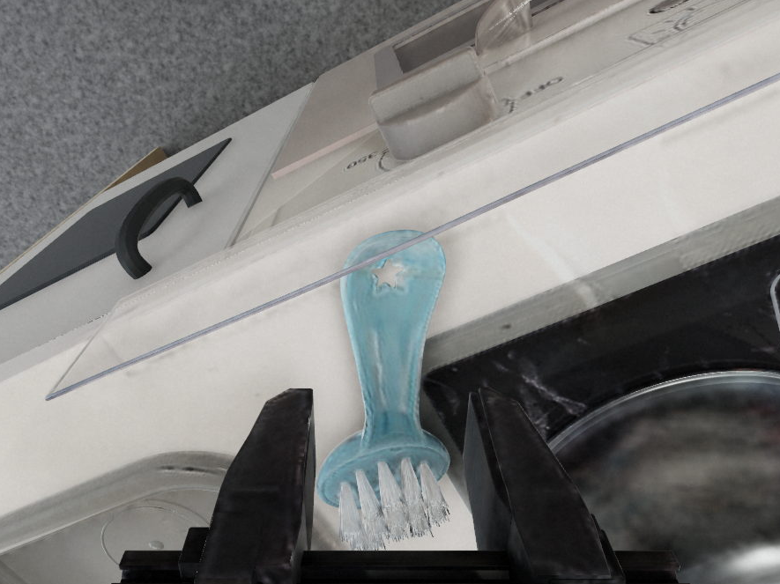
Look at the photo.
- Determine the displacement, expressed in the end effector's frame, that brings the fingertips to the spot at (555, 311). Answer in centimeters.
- Right: 4.7cm, then up: 1.6cm, then forward: 2.7cm
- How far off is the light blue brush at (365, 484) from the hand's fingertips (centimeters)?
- 3.1cm
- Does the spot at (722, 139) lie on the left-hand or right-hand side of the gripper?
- Right
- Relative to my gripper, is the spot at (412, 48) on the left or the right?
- Right
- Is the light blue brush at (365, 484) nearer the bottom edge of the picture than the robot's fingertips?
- Yes
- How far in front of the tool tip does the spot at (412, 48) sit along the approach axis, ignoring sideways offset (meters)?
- 0.339m
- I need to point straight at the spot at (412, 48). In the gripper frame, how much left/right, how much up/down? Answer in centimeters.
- Right: 3.2cm, then up: 5.4cm
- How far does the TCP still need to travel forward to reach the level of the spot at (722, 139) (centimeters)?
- 3.1cm
